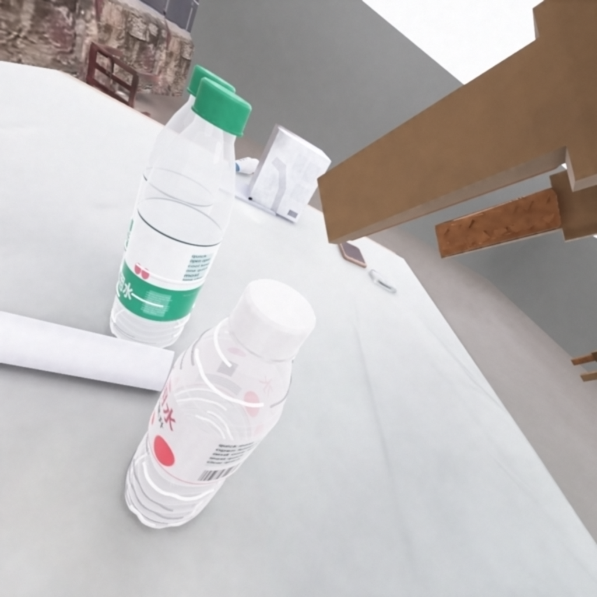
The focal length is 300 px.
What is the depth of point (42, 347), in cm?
20.6
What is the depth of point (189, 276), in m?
0.234
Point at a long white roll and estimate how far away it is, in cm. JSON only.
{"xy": [154, 362], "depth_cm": 23.6}
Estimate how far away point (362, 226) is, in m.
0.052
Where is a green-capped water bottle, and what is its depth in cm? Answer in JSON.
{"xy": [205, 175], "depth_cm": 19.4}
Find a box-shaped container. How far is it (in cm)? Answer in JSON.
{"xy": [275, 190], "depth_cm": 72.3}
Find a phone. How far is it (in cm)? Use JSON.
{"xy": [350, 255], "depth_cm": 78.3}
